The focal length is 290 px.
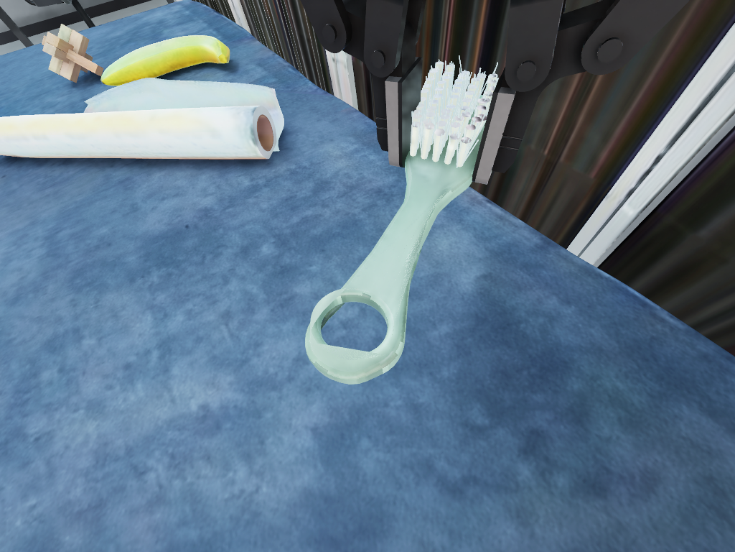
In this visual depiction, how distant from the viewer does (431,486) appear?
5.62 inches

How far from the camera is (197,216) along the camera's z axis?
268 mm

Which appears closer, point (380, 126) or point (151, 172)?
point (380, 126)

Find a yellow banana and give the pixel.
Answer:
(131, 67)

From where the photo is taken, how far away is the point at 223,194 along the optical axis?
281 mm

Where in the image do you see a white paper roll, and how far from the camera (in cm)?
[211, 126], 27.9 cm

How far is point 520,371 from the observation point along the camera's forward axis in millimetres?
168

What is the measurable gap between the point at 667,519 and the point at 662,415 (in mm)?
45

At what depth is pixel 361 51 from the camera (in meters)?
0.106

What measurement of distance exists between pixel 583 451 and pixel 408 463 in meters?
0.087

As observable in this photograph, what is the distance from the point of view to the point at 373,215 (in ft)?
0.807

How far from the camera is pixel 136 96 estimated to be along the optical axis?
0.373 metres

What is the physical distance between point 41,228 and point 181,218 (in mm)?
143

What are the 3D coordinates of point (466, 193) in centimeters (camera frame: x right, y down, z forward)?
(8.4, -7.0, 24.9)

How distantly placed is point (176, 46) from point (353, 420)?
568 mm

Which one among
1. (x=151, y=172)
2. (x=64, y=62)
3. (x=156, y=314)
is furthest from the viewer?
(x=64, y=62)

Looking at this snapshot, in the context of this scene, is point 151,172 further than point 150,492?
Yes

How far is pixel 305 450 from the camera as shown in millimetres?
157

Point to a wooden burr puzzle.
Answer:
(70, 47)

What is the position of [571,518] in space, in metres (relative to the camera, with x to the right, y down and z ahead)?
(0.092, 0.109, 0.132)

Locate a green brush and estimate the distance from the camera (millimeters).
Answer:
[441, 118], 120 millimeters
